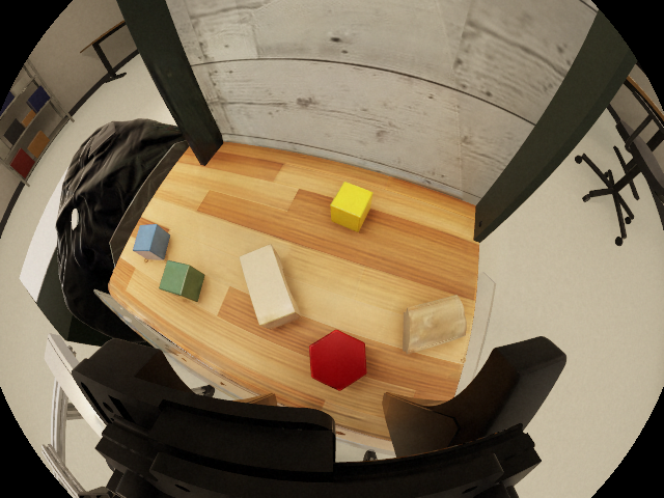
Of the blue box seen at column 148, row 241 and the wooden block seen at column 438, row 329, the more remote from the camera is the blue box.
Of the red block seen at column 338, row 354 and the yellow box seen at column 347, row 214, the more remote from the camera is the yellow box.
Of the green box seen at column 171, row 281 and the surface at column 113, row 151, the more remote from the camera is the surface at column 113, row 151.
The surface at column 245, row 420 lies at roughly 30 mm from the camera.
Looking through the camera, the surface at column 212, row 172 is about 269 mm away.
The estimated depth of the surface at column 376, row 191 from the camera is 248 mm.
